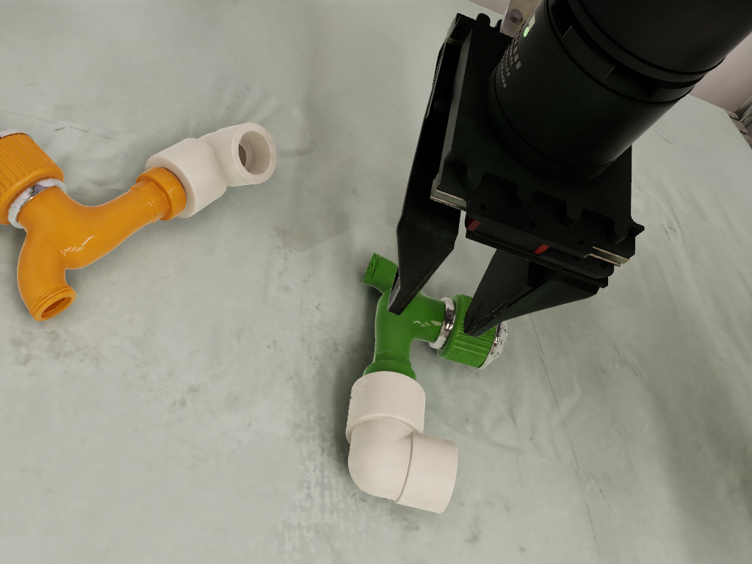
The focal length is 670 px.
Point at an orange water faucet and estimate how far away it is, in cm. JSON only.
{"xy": [42, 212], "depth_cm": 30.3}
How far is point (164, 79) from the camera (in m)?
0.440
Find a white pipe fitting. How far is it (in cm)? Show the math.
Position in the image: (421, 482)
Opposite edges: (394, 501), (411, 378)
Span in pixels = √((411 - 394)² + (501 - 378)²) = 124 px
Real span ≈ 5.7 cm
Distance from the camera = focal length × real span / span in pixels = 670 × 5.7 / 124 = 30.8 cm
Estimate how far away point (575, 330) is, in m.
0.459
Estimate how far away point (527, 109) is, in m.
0.230
